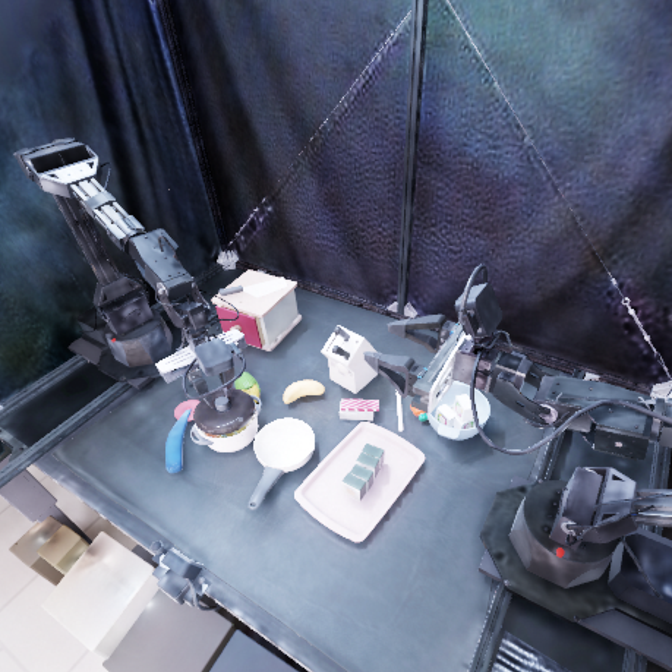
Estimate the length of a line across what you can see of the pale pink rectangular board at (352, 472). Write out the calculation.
Physical size ≈ 14.9 cm
Endpoints: (329, 454), (392, 504)
Size in pixels = sqrt((392 - 329)^2 + (504 - 454)^2) = 80 px
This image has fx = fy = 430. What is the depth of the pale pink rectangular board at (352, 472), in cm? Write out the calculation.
Distance = focal length * physical size / size in pixels = 430 * 14.9 / 80 = 80.1 cm
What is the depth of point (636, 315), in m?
0.81
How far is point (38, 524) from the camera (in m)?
1.29
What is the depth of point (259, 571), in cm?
66.7
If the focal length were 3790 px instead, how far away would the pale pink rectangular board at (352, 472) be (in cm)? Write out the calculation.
Distance = focal length * physical size / size in pixels = 3790 * 14.9 / 80 = 705.9 cm
